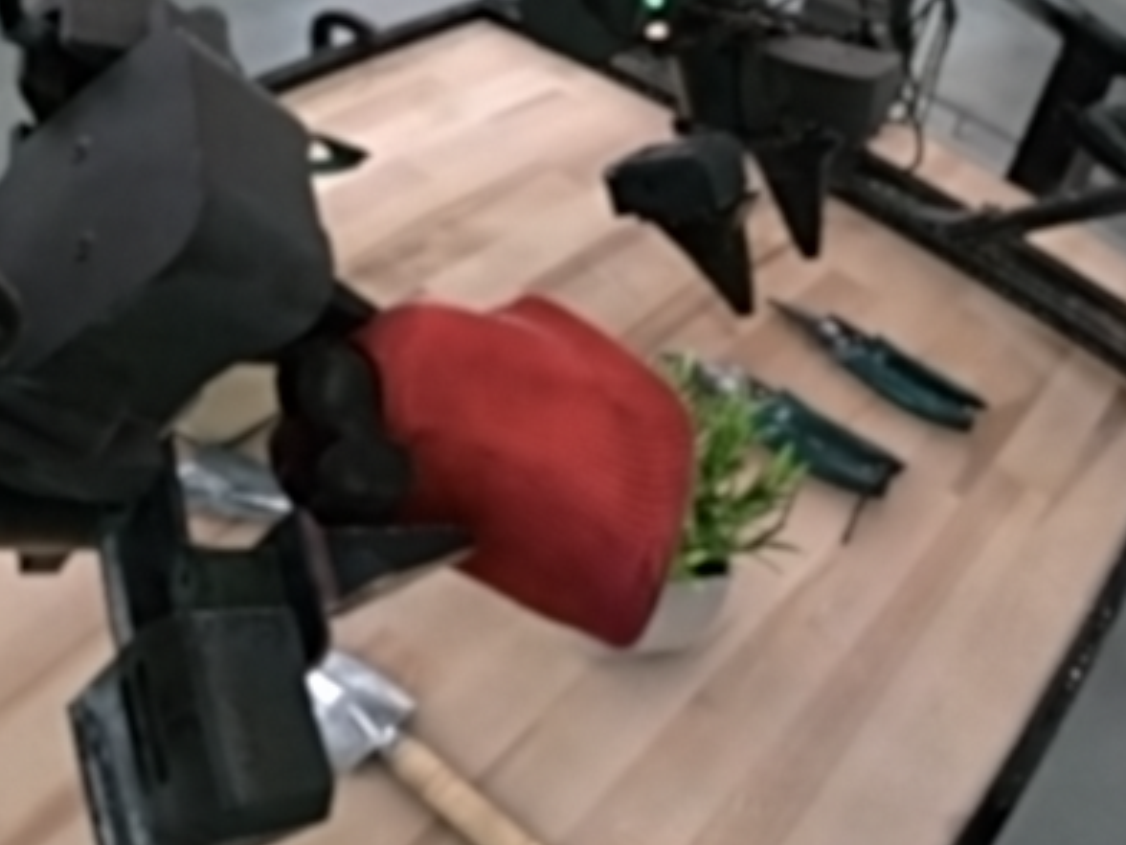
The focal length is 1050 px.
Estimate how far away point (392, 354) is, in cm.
24.0
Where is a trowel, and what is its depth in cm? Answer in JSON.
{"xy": [369, 699], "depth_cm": 44.8}
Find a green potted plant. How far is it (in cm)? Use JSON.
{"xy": [676, 628], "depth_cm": 48.0}
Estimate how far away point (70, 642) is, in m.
0.441
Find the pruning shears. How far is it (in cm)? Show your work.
Location: (900, 389)
Edges: (771, 298), (976, 425)
Span in pixels = √((976 − 771)² + (425 − 298)²) = 241 px
Actual span ≈ 16.0 cm
Depth = focal length × actual span ÷ span in pixels = 1050 × 16.0 ÷ 241 = 69.7 cm
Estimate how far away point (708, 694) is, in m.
0.498
